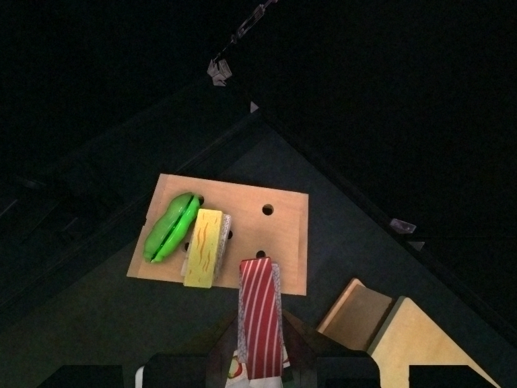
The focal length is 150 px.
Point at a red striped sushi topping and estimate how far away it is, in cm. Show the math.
Pixel: (255, 313)
Edges: (244, 320), (277, 316)
Size in the image = √((277 - 244)² + (320 - 316)²) = 33 px
Physical size ≈ 2.5 cm
Distance = focal length · physical size / size in the image = 150 · 2.5 / 33 = 11.4 cm
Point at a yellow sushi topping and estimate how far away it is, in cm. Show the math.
Pixel: (209, 248)
Edges: (191, 246), (218, 250)
Size in the image = √((218 - 191)² + (250 - 246)²) = 27 px
Physical size ≈ 2.7 cm
Distance = focal length · physical size / size in the image = 150 · 2.7 / 27 = 15.0 cm
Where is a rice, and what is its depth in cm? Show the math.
Pixel: (225, 223)
Edges: (217, 278), (228, 214)
Size in the image = √((228 - 217)² + (278 - 214)²) = 65 px
Physical size ≈ 6.9 cm
Distance = focal length · physical size / size in the image = 150 · 6.9 / 65 = 15.9 cm
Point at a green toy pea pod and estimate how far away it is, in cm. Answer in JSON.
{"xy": [191, 205], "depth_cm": 17.4}
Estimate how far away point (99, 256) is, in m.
0.281
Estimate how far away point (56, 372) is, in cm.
6.2
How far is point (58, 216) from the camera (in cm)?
21.9
